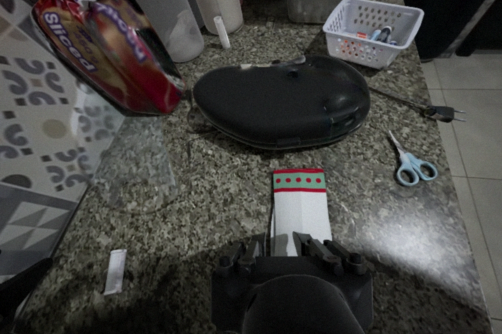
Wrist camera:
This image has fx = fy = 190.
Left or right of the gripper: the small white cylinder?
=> Left
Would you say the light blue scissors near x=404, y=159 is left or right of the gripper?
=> Right
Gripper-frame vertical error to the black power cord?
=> Up by 17.3 centimetres
